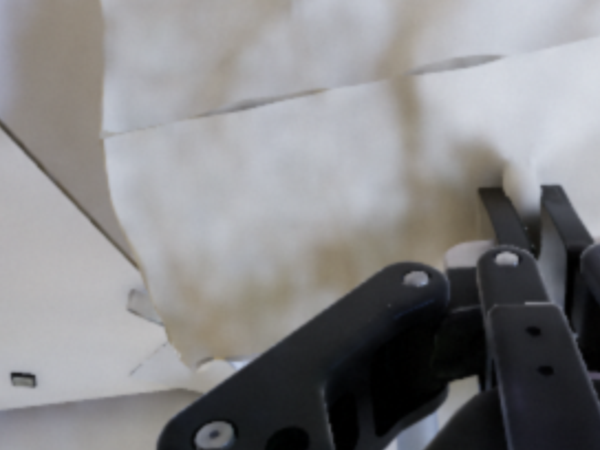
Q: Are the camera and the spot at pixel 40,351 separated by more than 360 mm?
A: yes
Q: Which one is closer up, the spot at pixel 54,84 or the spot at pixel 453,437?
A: the spot at pixel 453,437
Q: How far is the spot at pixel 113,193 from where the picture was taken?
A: roughly 179 mm
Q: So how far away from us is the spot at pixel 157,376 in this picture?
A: roughly 783 mm
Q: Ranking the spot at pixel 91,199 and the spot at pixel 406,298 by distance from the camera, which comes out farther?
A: the spot at pixel 91,199
